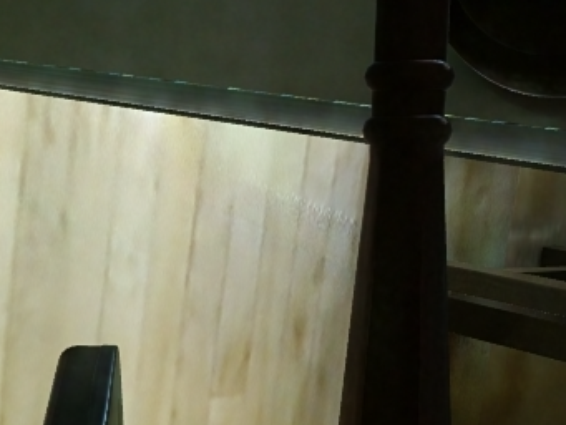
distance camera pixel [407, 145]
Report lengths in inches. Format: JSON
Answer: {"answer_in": 9}
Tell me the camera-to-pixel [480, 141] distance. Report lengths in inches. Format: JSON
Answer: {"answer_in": 11}
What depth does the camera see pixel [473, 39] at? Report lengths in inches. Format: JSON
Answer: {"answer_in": 11}
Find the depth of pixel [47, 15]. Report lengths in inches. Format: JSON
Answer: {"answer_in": 15}
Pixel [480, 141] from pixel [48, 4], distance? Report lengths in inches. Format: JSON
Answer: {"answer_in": 6}
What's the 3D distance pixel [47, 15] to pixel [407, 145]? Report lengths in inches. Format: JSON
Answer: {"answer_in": 7}
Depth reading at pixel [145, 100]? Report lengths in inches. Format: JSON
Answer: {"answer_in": 14}
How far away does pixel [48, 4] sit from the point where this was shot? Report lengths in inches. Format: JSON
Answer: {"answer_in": 15}
